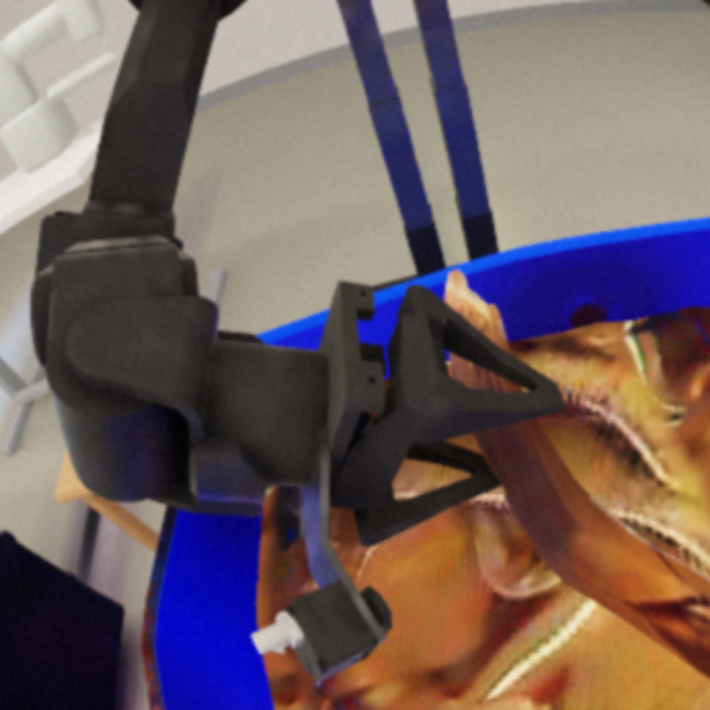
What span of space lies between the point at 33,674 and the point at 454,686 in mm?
1051

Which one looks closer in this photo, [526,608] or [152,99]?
[526,608]

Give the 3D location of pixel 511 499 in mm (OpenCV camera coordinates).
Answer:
(76, 70, 257)

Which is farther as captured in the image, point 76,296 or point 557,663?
point 557,663

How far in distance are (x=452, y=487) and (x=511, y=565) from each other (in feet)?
0.653

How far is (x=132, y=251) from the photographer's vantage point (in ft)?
0.785

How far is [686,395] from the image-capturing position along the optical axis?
45.9 cm

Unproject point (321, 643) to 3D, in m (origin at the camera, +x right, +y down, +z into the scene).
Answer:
(-0.013, 0.087, 0.154)

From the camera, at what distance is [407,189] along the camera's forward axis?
2.747ft

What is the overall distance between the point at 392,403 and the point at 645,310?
468 mm

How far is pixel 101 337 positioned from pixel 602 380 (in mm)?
448

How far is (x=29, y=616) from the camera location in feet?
3.229

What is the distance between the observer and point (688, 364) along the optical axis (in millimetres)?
475

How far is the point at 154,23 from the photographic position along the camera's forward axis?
1.514 ft

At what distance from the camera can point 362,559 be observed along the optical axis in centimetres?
45.9

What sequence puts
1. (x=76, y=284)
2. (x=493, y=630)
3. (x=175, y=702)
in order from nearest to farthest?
1. (x=76, y=284)
2. (x=175, y=702)
3. (x=493, y=630)

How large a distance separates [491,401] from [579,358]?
0.361 metres

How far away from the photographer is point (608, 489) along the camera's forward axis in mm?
419

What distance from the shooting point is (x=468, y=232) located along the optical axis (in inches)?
35.12

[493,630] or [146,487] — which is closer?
[146,487]

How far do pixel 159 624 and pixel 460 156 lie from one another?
721mm

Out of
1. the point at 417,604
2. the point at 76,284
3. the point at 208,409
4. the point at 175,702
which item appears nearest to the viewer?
the point at 208,409

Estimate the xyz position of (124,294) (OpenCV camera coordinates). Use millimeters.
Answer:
(-95, -27, 217)
